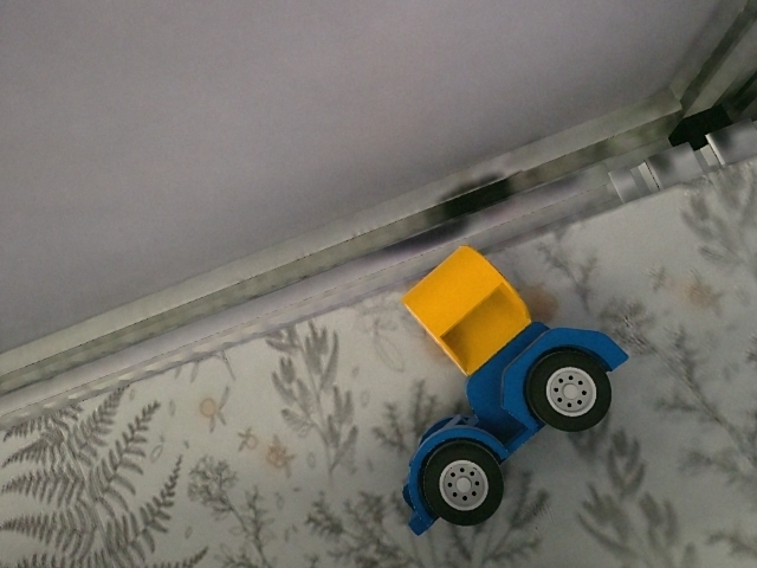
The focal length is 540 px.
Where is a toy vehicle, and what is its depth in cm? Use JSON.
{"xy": [573, 381], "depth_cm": 18.5}
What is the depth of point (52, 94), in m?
0.160
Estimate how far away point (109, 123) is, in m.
0.180
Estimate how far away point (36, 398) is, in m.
0.293
